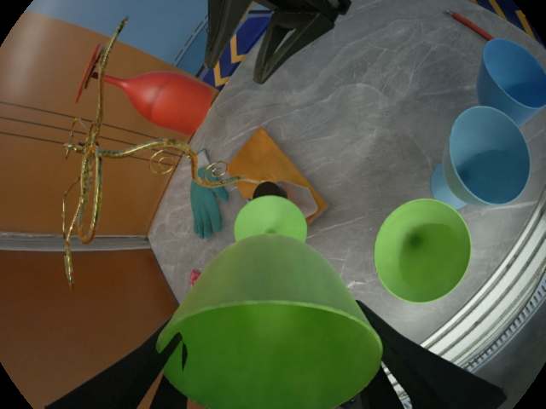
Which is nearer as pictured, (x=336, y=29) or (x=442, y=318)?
(x=442, y=318)

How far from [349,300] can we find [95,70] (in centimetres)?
58.4

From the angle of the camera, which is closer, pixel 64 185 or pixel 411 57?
pixel 411 57

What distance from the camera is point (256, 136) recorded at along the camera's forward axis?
0.421 metres

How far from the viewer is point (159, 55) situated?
38.3 centimetres

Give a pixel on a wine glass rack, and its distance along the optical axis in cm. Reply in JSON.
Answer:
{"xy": [258, 149], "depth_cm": 41.5}

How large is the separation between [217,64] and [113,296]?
74.0 cm

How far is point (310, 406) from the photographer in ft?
0.231

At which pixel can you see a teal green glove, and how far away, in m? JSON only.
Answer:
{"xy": [202, 220], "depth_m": 0.503}

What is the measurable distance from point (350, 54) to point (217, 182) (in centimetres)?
35.2

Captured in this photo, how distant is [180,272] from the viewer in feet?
1.883

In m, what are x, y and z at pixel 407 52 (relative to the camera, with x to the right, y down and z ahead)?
(0.245, -0.278, 0.274)

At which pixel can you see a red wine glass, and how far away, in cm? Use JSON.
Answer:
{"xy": [163, 99], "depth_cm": 21.2}

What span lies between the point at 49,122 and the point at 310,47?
0.629 m

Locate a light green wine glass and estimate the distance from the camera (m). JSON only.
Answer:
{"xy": [439, 236], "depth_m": 0.184}

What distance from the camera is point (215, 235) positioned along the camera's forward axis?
495 millimetres

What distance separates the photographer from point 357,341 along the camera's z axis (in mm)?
78

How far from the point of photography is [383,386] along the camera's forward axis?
61mm

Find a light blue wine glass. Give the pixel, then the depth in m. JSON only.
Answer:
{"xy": [488, 176], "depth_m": 0.153}

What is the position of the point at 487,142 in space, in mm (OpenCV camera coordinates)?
(223, -64, 140)

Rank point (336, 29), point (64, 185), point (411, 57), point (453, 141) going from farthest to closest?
point (64, 185) → point (336, 29) → point (411, 57) → point (453, 141)

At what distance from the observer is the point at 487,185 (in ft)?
0.503
